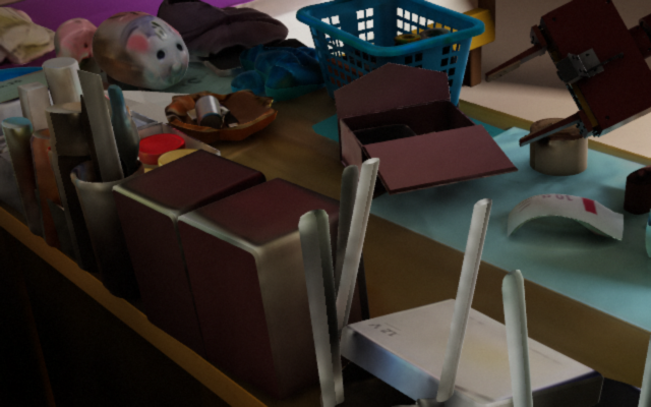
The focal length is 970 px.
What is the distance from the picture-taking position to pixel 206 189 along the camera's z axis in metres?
0.823

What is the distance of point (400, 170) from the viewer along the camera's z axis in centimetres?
105.2

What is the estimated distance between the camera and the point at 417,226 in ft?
3.436

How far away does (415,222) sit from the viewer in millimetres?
1056

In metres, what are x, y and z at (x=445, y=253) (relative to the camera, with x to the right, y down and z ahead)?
(0.122, 0.052, 0.993)

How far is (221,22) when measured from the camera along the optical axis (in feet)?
5.209

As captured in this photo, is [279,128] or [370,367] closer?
[370,367]

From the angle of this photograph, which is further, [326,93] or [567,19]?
[326,93]

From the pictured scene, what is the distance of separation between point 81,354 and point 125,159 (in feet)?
1.204

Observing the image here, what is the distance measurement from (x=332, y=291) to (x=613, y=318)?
0.325m

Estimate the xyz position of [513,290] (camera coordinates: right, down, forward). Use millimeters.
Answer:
(106, 49, 551)

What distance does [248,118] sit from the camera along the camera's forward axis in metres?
1.328

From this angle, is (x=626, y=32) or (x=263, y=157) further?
(x=263, y=157)

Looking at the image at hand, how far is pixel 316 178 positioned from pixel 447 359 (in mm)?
559

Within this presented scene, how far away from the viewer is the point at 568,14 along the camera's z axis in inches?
41.27

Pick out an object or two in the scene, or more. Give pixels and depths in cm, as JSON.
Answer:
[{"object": "dark maroon box", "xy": [214, 176], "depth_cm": 84.5}, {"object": "white router", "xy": [476, 365], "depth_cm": 70.6}, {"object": "pink cardboard box", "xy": [409, 93], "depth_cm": 119.4}]

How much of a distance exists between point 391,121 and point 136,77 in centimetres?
45.0

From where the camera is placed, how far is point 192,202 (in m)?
0.803
